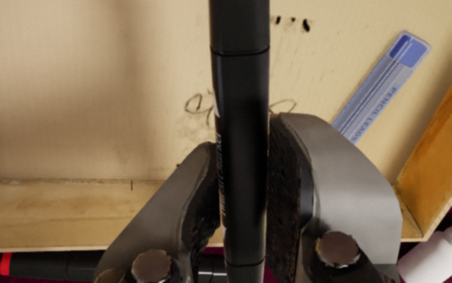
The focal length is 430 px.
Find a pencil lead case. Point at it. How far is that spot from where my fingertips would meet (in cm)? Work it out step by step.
Where the fingertips would meet: pixel (242, 147), depth ≈ 13.2 cm
Pencil lead case: pixel (376, 93), depth ≈ 19.9 cm
Forward = object depth - fingertip depth = 19.9 - 13.2 = 6.7 cm
Right of the fingertips ≈ 6.4 cm
Down from the fingertips ≈ -2.4 cm
Straight-line distance = sqrt(forward^2 + right^2 + down^2) = sqrt(6.7^2 + 6.4^2 + (-2.4)^2) = 9.6 cm
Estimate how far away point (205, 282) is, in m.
0.259
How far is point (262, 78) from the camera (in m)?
0.106
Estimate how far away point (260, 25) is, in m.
0.098
